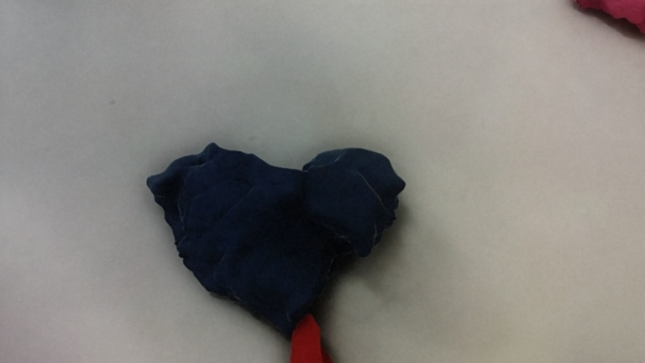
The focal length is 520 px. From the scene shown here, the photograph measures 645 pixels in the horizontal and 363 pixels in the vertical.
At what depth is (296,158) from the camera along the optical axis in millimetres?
181

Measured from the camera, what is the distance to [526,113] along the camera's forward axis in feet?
0.66

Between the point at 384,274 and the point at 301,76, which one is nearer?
the point at 384,274

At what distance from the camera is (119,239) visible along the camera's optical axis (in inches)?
6.33

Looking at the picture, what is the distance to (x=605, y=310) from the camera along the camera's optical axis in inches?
6.59

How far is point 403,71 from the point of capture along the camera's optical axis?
205mm

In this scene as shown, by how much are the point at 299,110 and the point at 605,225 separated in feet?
0.38

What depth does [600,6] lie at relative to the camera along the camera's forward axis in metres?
0.23

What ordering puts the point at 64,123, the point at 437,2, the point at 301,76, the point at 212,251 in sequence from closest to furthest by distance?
the point at 212,251
the point at 64,123
the point at 301,76
the point at 437,2

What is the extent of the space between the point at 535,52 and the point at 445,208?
0.09m

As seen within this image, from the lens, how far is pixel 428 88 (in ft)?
0.67

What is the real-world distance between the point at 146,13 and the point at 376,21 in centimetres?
9.2

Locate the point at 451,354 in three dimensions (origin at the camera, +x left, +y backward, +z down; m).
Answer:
(-0.038, -0.155, 0.051)

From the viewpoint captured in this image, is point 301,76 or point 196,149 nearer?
point 196,149

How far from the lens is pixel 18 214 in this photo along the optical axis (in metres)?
0.16

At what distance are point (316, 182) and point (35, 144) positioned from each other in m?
0.10

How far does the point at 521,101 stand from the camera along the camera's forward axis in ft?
0.67

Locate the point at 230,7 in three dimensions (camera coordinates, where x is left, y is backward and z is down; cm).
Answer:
(3.7, -21.2, -7.0)

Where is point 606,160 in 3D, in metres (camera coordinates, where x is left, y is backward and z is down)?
(-0.106, -0.196, -0.008)

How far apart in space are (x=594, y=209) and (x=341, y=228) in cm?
10.1

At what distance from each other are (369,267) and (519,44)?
0.12m

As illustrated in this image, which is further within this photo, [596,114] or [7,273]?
[596,114]

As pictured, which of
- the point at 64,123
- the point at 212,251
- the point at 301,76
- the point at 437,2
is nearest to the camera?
the point at 212,251
